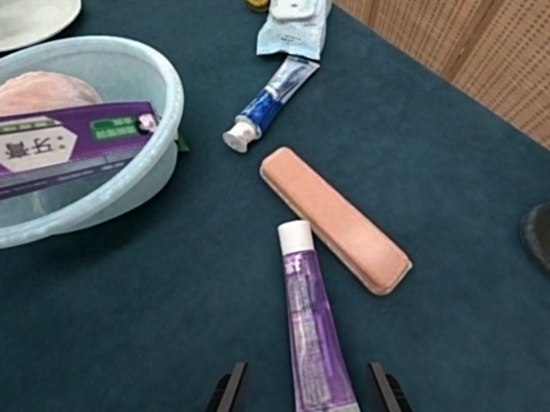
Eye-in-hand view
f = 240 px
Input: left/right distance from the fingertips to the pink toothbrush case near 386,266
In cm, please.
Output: right: 8 cm
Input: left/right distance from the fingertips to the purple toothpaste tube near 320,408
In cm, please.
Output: right: 1 cm
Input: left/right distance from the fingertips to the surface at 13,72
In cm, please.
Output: left: 35 cm
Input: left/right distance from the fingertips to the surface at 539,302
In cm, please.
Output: right: 23 cm
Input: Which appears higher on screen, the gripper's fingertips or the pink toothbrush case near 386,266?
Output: the pink toothbrush case near 386,266
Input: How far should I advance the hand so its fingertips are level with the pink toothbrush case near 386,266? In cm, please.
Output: about 9 cm
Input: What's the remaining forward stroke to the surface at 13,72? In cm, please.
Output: about 14 cm
